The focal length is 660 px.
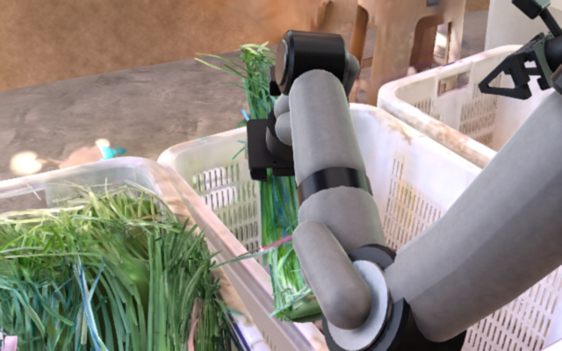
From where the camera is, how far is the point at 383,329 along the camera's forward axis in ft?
1.385

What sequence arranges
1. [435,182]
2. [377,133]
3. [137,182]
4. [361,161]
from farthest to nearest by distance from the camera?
[377,133] > [435,182] > [137,182] > [361,161]

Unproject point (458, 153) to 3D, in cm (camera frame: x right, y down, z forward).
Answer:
(32.2, -4.0, 118.9)

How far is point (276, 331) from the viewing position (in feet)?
2.943

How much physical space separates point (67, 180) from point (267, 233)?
41.6cm

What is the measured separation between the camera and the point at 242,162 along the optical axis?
4.037 ft

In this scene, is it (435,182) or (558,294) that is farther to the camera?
(435,182)

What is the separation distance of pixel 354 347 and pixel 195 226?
498mm

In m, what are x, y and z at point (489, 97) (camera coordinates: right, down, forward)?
(0.498, -0.185, 1.570)

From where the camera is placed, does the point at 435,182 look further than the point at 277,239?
Yes

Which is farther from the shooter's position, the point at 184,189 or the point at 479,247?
the point at 184,189

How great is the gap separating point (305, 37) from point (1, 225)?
62.0 centimetres

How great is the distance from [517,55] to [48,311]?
0.700 meters

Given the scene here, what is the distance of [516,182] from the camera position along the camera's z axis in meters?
0.366

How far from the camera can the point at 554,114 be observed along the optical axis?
0.355 metres

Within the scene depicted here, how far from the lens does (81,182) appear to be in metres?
1.069

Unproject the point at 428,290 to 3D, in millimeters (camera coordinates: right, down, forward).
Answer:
(91, 71, 407)

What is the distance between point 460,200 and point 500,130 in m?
1.319

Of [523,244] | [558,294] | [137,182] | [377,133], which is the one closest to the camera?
[523,244]

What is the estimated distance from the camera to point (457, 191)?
45.19 inches

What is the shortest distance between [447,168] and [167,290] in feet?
1.935

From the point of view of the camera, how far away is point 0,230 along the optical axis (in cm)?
99.8

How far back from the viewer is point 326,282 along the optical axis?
0.443 meters
